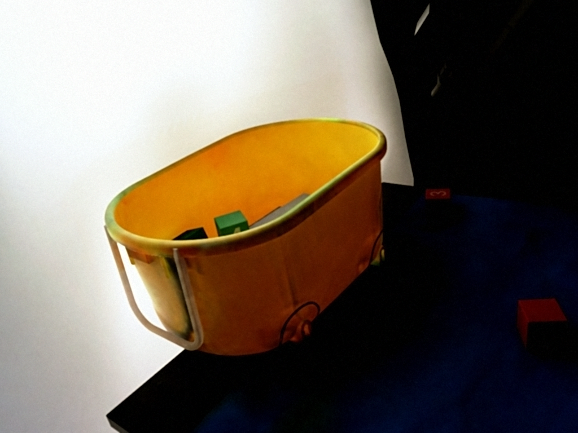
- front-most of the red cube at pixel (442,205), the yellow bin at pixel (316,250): The yellow bin.
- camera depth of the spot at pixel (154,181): 52.8cm.
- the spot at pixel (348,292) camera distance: 52.1cm.
